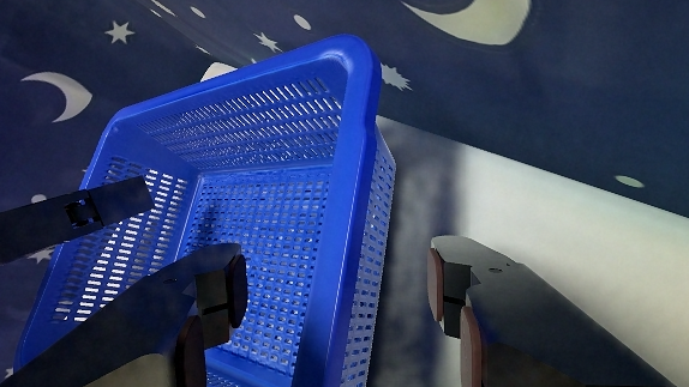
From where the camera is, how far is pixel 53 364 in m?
0.084

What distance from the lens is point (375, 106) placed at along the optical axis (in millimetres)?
188

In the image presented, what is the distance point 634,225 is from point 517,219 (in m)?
0.057

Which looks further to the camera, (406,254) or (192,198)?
(192,198)

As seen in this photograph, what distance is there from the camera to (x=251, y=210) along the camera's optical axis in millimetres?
369

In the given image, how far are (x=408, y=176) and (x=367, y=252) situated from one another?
80mm

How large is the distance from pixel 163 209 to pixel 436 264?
355mm

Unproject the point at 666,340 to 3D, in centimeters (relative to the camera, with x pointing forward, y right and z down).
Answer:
(17.2, 15.3, 7.0)

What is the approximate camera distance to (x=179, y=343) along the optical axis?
100mm

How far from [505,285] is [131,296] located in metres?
0.126

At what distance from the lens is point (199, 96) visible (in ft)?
0.956

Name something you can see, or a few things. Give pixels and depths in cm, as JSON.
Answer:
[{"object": "blue plastic basket", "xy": [336, 254], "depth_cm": 16.3}]

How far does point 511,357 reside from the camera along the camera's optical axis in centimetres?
8.5

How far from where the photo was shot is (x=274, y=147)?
33.0cm

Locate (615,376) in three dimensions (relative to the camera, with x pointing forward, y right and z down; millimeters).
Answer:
(73, 54, 37)

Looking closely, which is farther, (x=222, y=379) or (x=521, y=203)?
(x=222, y=379)

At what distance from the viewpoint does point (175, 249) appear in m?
0.419
